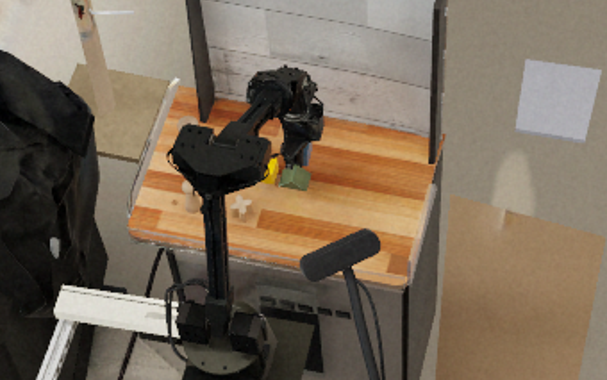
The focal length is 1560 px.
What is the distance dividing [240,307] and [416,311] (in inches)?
17.20

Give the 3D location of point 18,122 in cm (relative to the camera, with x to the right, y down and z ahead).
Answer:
(-40.3, -9.7, 226.3)

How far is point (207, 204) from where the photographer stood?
1.755 metres

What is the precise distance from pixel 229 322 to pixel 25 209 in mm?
425

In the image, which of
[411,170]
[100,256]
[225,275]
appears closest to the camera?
[225,275]

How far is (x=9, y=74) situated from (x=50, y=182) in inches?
7.81

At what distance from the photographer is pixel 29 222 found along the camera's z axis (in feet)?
7.181

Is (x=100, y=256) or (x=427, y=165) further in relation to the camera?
(x=100, y=256)

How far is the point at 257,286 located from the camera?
87.16 inches

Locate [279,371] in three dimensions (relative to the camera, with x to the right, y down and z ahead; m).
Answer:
(-0.031, 0.234, 2.018)

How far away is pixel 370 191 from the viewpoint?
2.180 metres

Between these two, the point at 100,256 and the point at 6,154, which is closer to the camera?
the point at 6,154

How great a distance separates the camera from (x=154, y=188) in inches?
86.70

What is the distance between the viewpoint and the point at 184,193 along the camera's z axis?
219.5cm

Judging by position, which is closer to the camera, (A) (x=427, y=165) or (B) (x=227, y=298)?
(B) (x=227, y=298)

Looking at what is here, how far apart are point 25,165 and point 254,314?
0.507 meters

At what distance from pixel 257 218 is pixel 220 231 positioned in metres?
0.386

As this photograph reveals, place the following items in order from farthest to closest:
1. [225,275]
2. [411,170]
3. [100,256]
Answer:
[100,256], [411,170], [225,275]

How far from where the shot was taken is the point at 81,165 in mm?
2397

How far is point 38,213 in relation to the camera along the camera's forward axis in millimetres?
2201

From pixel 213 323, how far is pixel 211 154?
263mm

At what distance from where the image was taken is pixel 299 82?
1957 millimetres

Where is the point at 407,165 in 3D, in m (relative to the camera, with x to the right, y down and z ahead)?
(0.147, -0.035, 2.201)
